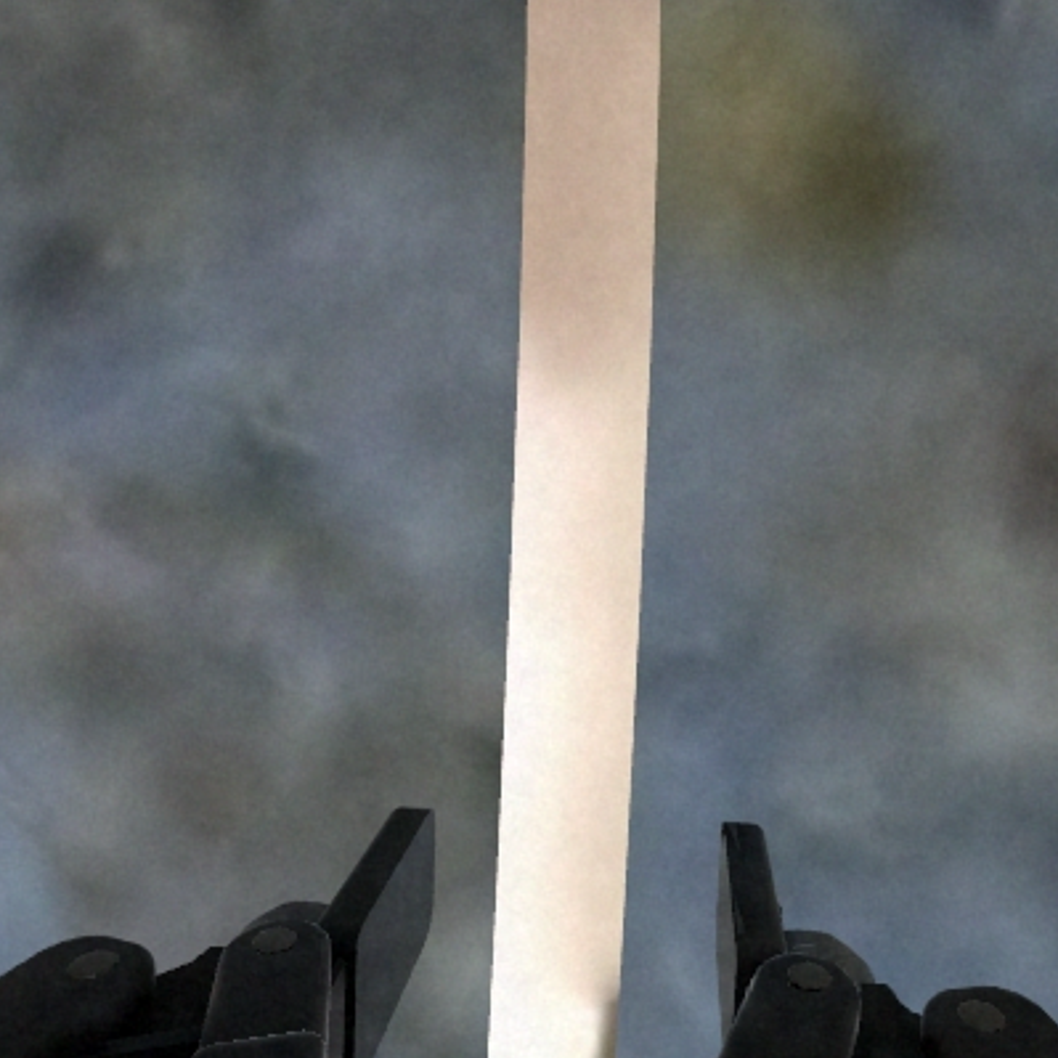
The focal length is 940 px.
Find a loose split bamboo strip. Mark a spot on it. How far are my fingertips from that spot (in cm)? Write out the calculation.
Where the fingertips would meet: pixel (577, 865), depth ≈ 15.8 cm
Loose split bamboo strip: pixel (584, 627), depth ≈ 15.8 cm
Forward = object depth - fingertip depth = 15.8 - 15.8 = 0.0 cm
Right of the fingertips ≈ 0.1 cm
Down from the fingertips ≈ -4.0 cm
Total distance = sqrt(forward^2 + right^2 + down^2) = sqrt(0.0^2 + 0.1^2 + (-4.0)^2) = 4.0 cm
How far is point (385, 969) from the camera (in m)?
0.130
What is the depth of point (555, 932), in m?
0.161
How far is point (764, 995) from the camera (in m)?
0.105
